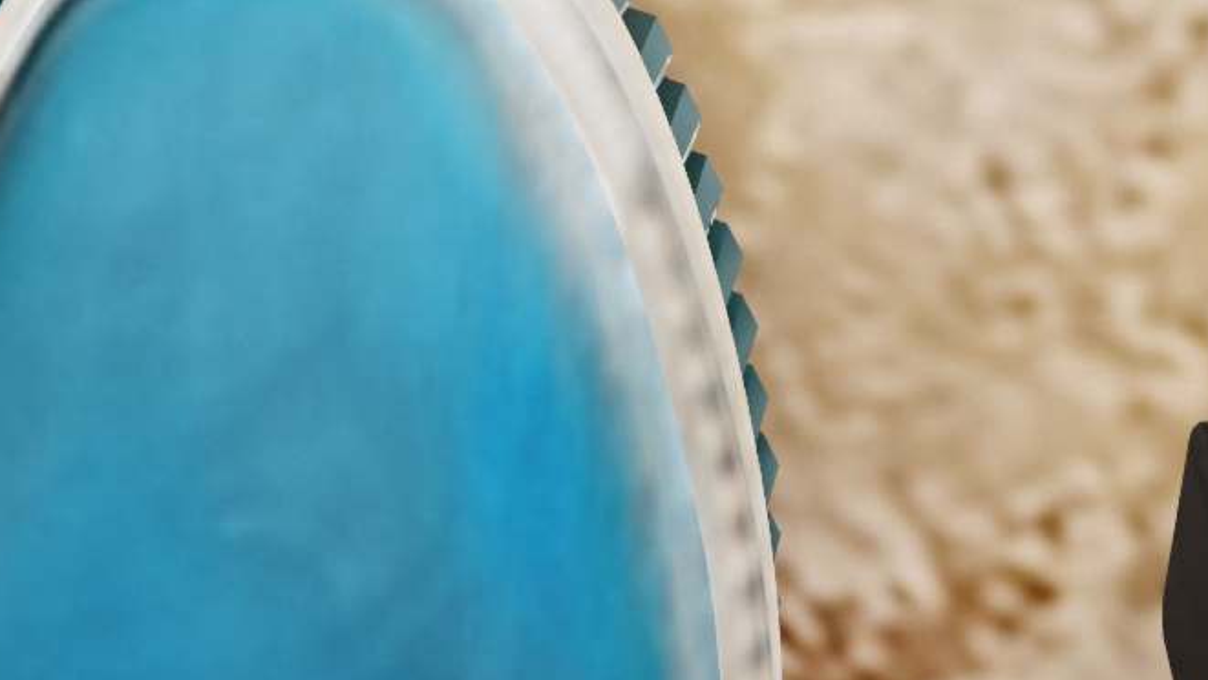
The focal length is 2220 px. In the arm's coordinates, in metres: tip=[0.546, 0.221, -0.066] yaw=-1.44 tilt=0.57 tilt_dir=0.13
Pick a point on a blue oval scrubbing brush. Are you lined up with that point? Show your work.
Blue oval scrubbing brush: at (286, 95)
Going straight down, the gripper lands at: (484, 489)
Error right in the picture ~ -0.011 m
Error up in the picture ~ 0.024 m
Picture right, in the arm's axes = (cos(yaw), sin(yaw)) = (cos(-1.44), sin(-1.44)) = (0.130, -0.991)
Picture up, in the arm's axes = (-sin(yaw), cos(yaw)) = (0.991, 0.130)
Move = error right * picture right + error up * picture up = -0.011 * (0.130, -0.991) + 0.024 * (0.991, 0.130) = (0.022, 0.014) m
Goal = tip + move = (0.546, 0.221) + (0.022, 0.014) = (0.568, 0.235) m
Distance to move = sqrt(0.022**2 + 0.014**2) = 0.026 m
Lined up (within 0.02 m)? 0.026 >= 0.02, so no
